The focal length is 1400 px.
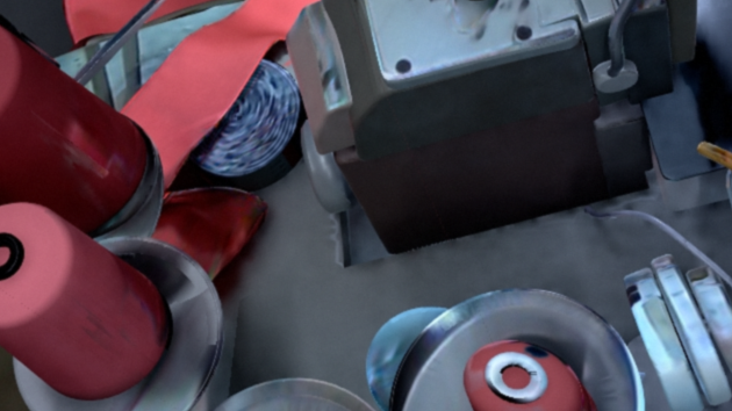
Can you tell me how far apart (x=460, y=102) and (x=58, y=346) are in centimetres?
28.2

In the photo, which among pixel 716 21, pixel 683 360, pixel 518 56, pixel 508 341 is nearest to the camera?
pixel 508 341

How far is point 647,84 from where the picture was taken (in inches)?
34.12

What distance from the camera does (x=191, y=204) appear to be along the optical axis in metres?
1.005

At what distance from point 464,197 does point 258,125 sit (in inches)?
6.40

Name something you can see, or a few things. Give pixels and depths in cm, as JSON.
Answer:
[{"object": "long metal tweezers", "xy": [90, 65], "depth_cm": 105.2}, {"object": "red thread cone", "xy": [528, 397], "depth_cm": 66.2}]

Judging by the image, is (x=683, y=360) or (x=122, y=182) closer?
(x=683, y=360)

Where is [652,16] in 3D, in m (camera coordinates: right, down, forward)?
(0.161, -0.106, 0.790)

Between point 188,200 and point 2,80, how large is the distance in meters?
0.299

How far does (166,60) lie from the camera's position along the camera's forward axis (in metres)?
1.058

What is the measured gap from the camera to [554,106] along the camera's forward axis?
2.849ft

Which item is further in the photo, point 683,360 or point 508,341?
point 683,360

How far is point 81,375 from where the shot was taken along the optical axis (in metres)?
0.753

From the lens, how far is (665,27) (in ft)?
2.638

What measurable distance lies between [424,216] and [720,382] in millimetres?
295

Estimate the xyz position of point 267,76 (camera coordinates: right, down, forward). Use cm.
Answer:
(-7.2, -9.5, 103.1)

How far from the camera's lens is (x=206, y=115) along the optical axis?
1022 millimetres

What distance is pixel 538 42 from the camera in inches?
31.16
